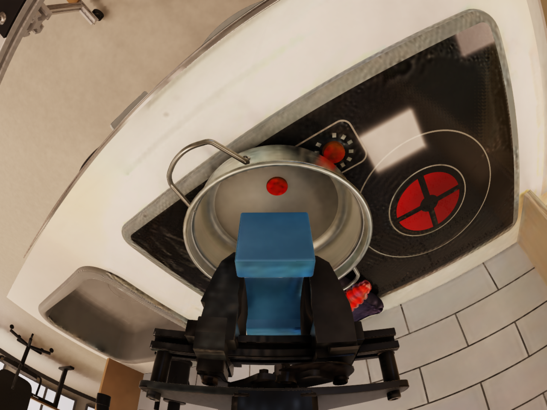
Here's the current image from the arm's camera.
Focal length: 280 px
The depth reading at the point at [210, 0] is 60.0 centimeters.
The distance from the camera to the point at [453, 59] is 11.1 centimeters.
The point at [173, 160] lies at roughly 11.6 centimeters from the camera.
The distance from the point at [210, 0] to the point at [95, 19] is 32.5 centimeters.
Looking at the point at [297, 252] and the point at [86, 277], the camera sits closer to the point at [297, 252].
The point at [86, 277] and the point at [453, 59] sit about 32.1 centimeters from each other.
